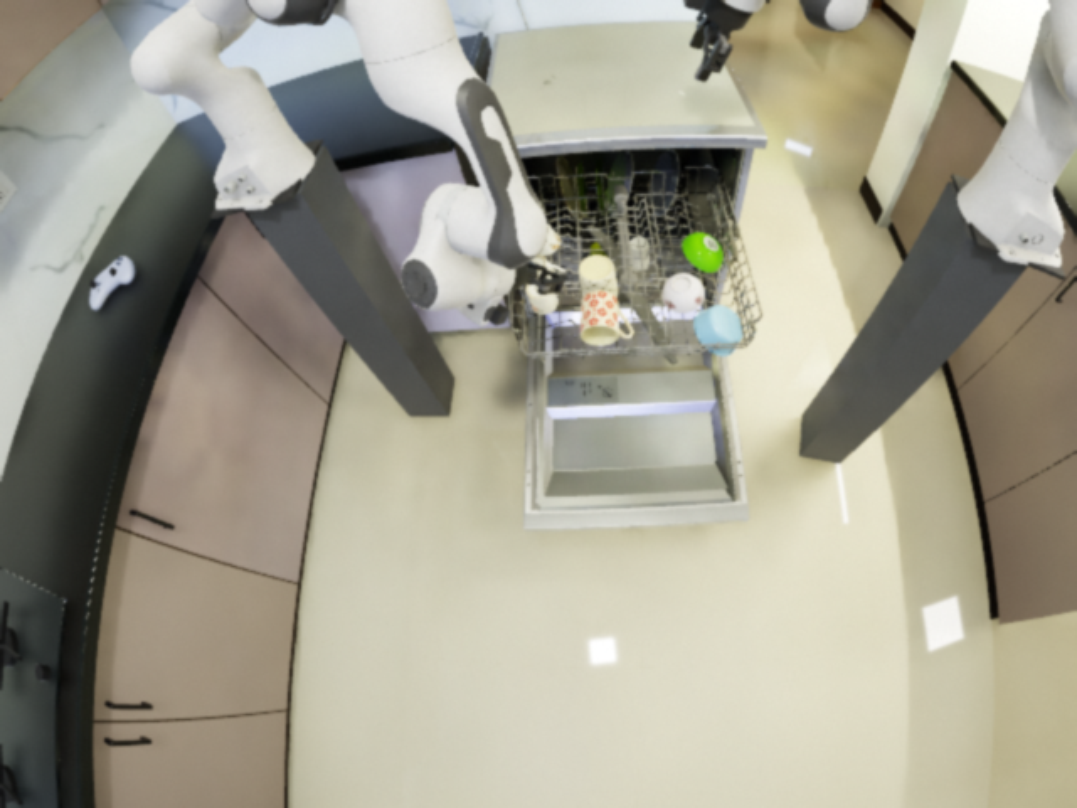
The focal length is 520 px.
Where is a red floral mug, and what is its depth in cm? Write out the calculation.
Position in the image: (599, 315)
Edges: (606, 291), (606, 345)
Size in pixels = 345 − 291 = 54 px
Actual size ≈ 11.6 cm
Depth = focal length × actual size / size in pixels = 520 × 11.6 / 54 = 111.7 cm
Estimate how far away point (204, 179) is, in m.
1.120
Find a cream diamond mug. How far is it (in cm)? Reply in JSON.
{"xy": [591, 276], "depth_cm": 107.7}
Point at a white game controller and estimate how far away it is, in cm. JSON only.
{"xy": [113, 275], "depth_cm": 96.8}
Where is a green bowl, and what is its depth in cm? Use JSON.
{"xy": [710, 253], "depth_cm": 110.6}
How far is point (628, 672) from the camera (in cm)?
125.0
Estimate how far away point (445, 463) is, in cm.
158.8
